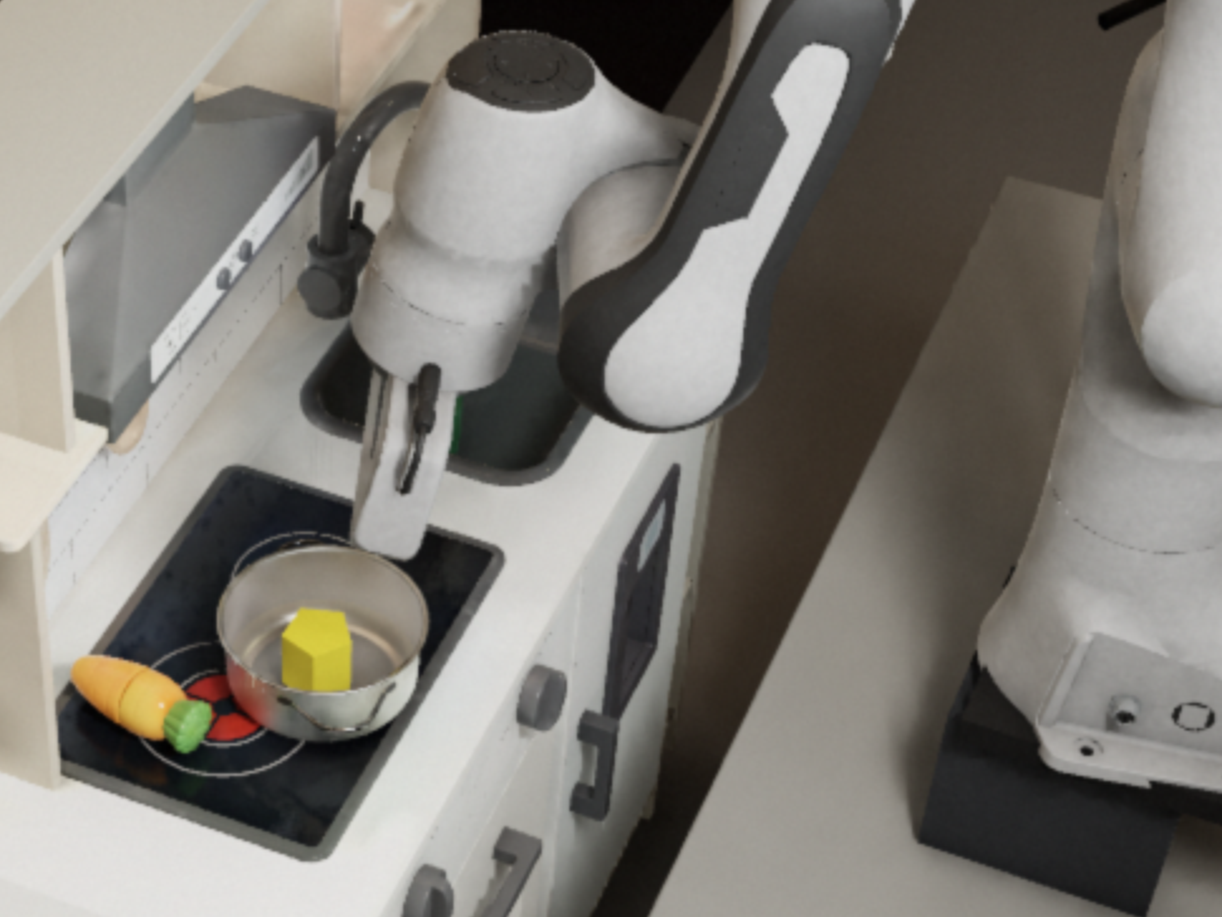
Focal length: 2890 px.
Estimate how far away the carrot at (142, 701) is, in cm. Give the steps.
Actual size ≈ 8.8 cm
Opposite edges: (73, 666), (206, 733)
Apparent size = √((206 − 73)² + (733 − 666)²) = 149 px
Depth = focal length × actual size / apparent size = 2890 × 8.8 / 149 = 170.7 cm
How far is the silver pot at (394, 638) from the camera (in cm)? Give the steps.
Actual size ≈ 11.7 cm
Opposite edges: (219, 639), (425, 639)
Apparent size = 425 − 219 = 206 px
Depth = focal length × actual size / apparent size = 2890 × 11.7 / 206 = 164.1 cm
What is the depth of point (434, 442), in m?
1.464
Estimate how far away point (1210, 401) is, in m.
1.396
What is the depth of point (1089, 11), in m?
3.177
